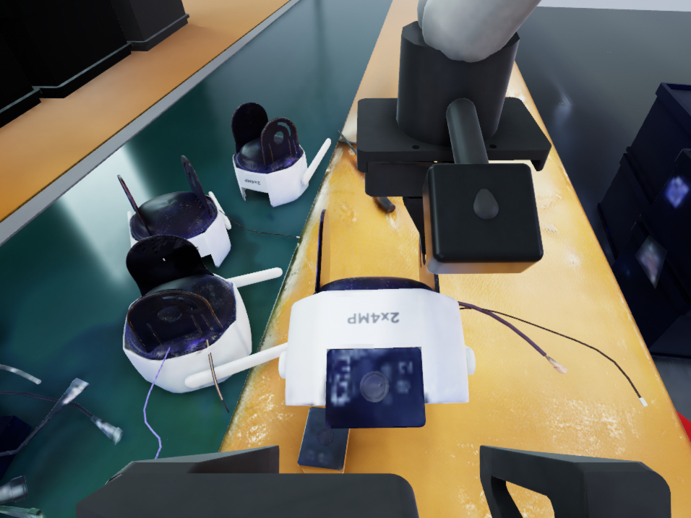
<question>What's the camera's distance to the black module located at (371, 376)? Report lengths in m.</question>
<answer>about 0.205 m</answer>
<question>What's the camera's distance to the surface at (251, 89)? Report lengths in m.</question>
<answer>about 1.060 m</answer>
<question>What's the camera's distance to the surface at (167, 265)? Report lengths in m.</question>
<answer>about 0.422 m</answer>
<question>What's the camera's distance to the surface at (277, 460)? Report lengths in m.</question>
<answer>about 0.159 m</answer>
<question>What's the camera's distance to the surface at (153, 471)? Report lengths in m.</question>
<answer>about 0.090 m</answer>
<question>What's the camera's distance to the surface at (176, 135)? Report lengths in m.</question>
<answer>about 0.871 m</answer>
